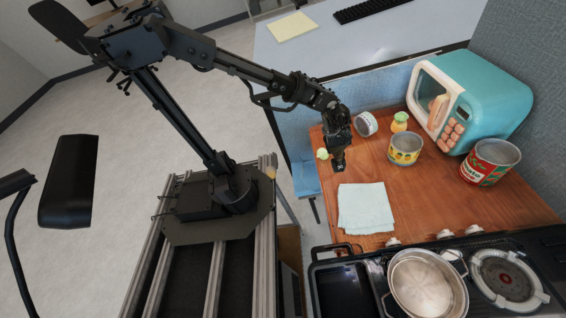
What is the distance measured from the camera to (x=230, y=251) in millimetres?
492

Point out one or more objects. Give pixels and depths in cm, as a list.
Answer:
- red can (491,168): 38.1 cm
- small can (362,121): 55.6 cm
- silver pot (438,295): 31.0 cm
- folded cloth (366,198): 47.2 cm
- teal toy microwave (493,108): 37.3 cm
- computer keyboard (354,14): 94.0 cm

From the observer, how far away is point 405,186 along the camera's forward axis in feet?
1.54

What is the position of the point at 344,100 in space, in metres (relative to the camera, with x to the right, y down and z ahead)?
(0.198, -0.186, 0.657)

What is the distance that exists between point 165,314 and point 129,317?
0.239 feet

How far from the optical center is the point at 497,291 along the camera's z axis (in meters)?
0.30

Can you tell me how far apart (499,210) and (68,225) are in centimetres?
61.9

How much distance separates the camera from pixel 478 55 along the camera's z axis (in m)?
0.45

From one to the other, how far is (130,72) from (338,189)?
1.478 feet

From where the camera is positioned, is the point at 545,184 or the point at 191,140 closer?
the point at 191,140

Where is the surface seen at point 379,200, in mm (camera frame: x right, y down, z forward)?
(218, 94, 462)

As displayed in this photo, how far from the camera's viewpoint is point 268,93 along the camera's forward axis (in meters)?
0.79

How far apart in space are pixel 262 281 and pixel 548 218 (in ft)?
1.76

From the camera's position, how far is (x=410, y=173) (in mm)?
486

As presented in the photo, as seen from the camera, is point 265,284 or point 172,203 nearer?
point 265,284

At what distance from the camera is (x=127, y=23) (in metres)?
0.19

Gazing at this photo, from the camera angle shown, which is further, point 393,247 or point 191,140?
point 393,247

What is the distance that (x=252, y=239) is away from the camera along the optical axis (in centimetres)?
49.7
